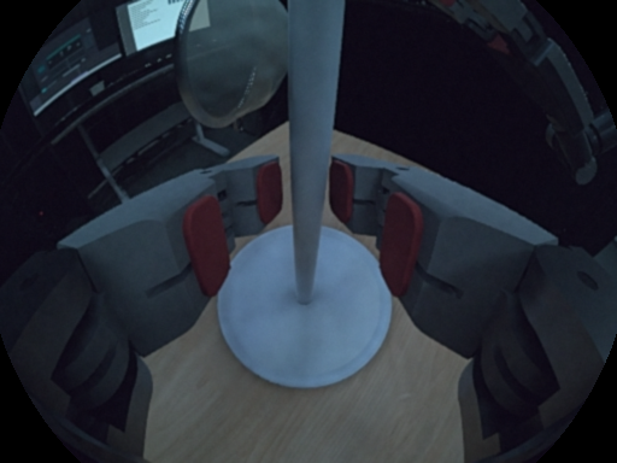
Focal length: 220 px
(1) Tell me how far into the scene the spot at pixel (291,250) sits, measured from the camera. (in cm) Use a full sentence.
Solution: The range from the camera to the spot at pixel (291,250) is 28.8 centimeters.
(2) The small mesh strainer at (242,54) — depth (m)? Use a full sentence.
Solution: The small mesh strainer at (242,54) has a depth from the camera of 0.050 meters.
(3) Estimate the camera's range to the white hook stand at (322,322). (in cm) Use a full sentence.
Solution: In camera coordinates, the white hook stand at (322,322) has a depth of 23.3 centimeters.
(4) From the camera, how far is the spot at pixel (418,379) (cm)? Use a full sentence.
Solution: The camera sees the spot at pixel (418,379) at a depth of 19.8 centimeters.
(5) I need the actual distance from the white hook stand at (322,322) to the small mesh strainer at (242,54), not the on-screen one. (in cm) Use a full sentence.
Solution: The white hook stand at (322,322) and the small mesh strainer at (242,54) are 24.1 centimeters apart.
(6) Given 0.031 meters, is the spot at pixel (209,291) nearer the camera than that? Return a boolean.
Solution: false
